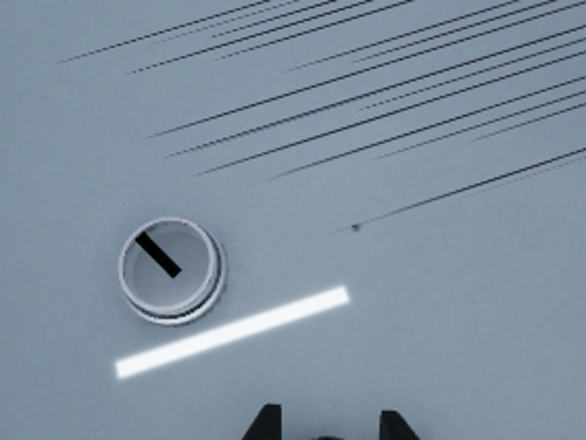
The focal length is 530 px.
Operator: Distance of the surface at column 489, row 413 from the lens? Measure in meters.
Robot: About 0.134 m from the camera.
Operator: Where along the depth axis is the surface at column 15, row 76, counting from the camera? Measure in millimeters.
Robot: The camera is 170 mm from the surface at column 15, row 76.
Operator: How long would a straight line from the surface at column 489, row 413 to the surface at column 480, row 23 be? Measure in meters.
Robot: It's about 0.118 m.
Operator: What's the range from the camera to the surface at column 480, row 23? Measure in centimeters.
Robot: 17.2 cm or so.
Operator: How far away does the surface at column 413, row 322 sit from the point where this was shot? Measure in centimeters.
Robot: 14.2 cm or so.
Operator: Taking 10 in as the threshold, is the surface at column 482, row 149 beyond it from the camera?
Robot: No
